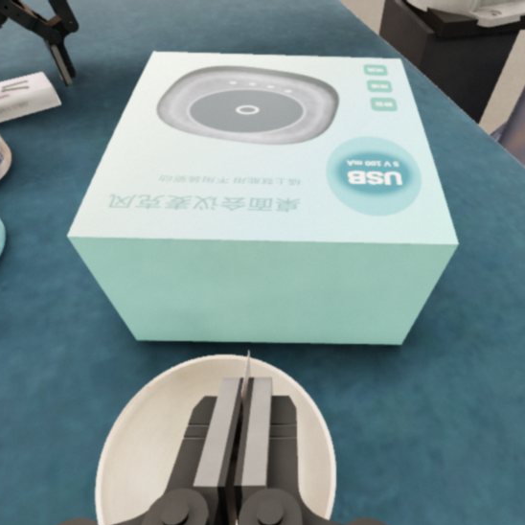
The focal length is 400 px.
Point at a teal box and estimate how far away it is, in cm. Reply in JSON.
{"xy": [276, 239], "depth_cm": 16.3}
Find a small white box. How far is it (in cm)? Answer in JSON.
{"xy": [43, 95], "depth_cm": 37.8}
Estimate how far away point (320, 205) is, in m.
0.176
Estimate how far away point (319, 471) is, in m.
0.135
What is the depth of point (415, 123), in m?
0.214
